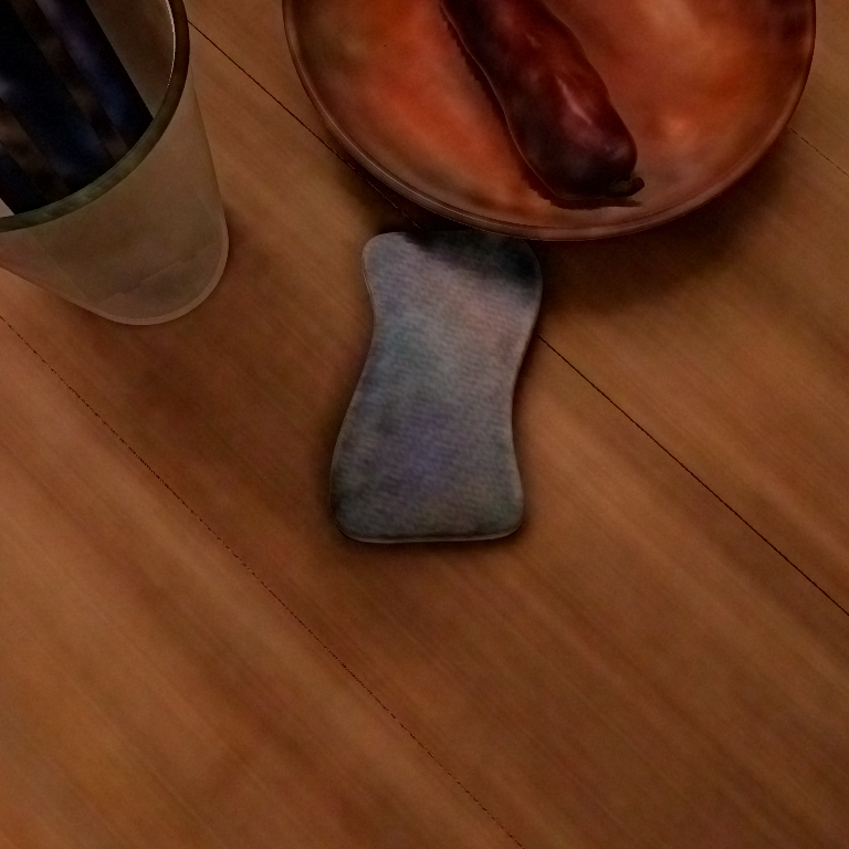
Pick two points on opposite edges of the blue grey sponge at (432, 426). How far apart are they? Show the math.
Actual span ~ 12.3 cm
Edge pixels: (423, 542), (448, 231)
Span in pixels = sqrt((448 - 423)**2 + (542 - 231)**2) = 312 px
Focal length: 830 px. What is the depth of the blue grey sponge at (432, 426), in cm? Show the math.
Depth = focal length * actual span / span in pixels = 830 * 12.3 / 312 = 32.7 cm
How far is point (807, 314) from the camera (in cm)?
34.8
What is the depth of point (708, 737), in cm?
30.9
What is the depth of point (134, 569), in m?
0.315
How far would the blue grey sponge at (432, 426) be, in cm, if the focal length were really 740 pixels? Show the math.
Depth = focal length * actual span / span in pixels = 740 * 12.3 / 312 = 29.2 cm
